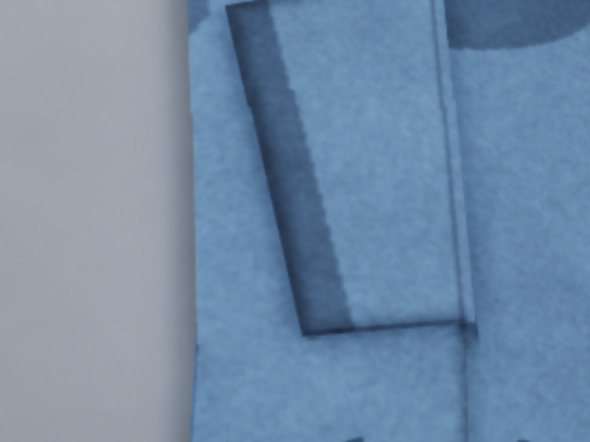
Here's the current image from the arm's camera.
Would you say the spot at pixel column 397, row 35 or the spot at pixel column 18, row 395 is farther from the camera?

The spot at pixel column 397, row 35.

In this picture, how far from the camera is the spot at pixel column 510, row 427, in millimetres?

340 millimetres.

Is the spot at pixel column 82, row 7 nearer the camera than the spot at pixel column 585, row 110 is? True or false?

True.

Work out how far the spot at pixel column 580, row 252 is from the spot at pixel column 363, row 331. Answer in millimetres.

94 millimetres.

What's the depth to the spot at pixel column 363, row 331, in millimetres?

325 millimetres.

